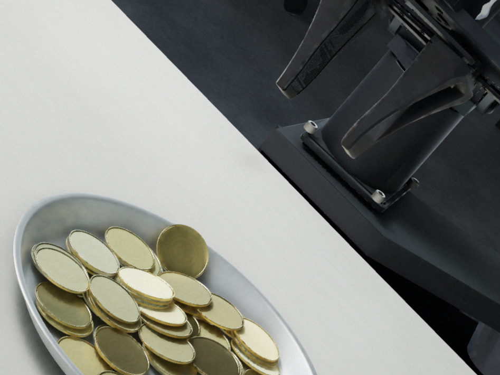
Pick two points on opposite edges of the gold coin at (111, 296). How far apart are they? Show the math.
True span ≈ 3.3 cm
Edges: (91, 276), (136, 321)
Span in the image = √((136 − 91)² + (321 − 276)²) = 64 px
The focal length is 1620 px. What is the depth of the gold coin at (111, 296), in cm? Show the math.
Depth = focal length × true span / span in the image = 1620 × 3.3 / 64 = 83.5 cm
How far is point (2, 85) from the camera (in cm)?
97.2
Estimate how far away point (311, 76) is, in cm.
85.7
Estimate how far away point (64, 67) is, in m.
1.045
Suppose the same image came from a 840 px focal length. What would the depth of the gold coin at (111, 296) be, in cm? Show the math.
Depth = focal length × true span / span in the image = 840 × 3.3 / 64 = 43.3 cm
